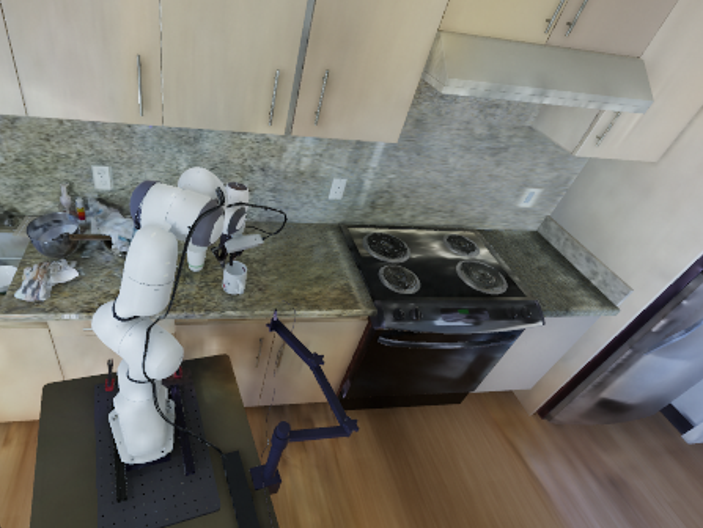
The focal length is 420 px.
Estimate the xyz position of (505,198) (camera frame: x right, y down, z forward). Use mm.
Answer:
(765, -345, 2431)

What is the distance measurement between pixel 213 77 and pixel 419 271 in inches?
48.80

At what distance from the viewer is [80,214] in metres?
1.62

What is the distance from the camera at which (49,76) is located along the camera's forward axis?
3.531 ft

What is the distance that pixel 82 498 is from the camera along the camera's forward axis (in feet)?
3.14

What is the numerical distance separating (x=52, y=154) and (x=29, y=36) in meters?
0.60

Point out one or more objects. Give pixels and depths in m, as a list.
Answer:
- metal mixing bowl (44, 223): 1.464 m

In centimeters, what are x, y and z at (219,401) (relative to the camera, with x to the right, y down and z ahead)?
(-43.9, 44.7, 128.8)

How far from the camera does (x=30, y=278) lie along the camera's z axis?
4.170 feet

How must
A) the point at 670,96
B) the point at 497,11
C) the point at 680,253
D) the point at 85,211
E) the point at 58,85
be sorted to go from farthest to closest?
1. the point at 680,253
2. the point at 670,96
3. the point at 85,211
4. the point at 497,11
5. the point at 58,85

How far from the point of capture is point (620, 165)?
2.28 metres

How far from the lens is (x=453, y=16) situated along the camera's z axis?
139.5cm

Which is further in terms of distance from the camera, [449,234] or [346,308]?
[449,234]

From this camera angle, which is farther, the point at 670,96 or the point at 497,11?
the point at 670,96

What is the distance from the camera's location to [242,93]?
131.2 centimetres

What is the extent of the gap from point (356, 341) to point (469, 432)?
1.04 m

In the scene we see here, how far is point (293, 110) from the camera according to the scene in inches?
55.94

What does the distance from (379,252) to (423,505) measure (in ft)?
4.04
